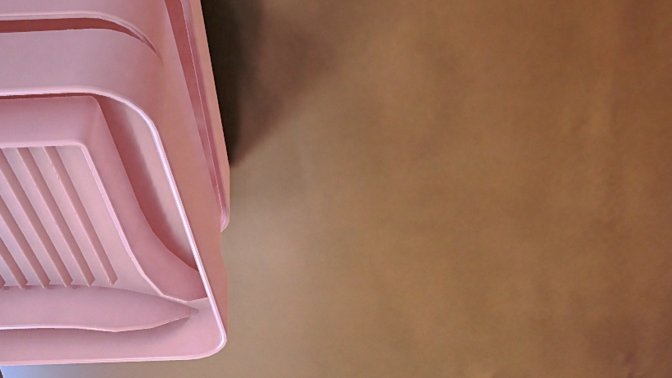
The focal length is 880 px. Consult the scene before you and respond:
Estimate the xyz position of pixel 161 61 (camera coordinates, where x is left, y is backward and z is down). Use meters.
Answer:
(0.021, -0.107, -0.015)

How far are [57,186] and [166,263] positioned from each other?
0.80 inches

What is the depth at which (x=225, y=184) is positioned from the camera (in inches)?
5.88

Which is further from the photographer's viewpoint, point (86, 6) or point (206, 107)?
point (206, 107)

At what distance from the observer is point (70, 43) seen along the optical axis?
0.101 meters

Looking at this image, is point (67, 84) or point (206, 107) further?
point (206, 107)

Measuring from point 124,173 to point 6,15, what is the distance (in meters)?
0.026

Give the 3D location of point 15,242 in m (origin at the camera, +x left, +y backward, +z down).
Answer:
(0.047, -0.130, 0.008)

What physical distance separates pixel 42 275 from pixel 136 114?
0.128 feet

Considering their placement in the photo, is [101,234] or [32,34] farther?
[101,234]

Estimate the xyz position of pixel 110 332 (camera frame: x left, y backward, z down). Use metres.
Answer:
(0.037, -0.145, 0.024)

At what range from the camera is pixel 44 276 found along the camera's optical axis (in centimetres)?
13.8

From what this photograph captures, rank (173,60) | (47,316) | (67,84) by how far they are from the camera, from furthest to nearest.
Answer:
(47,316) > (173,60) > (67,84)

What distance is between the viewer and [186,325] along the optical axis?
145mm

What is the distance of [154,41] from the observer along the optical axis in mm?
107

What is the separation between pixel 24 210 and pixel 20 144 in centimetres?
2.2

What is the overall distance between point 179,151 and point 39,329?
2.11 inches

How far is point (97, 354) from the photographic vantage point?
143mm

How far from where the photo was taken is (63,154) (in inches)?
4.60

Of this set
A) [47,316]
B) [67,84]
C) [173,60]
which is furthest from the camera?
[47,316]

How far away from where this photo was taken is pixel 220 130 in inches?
5.81

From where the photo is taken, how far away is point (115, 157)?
0.115 m
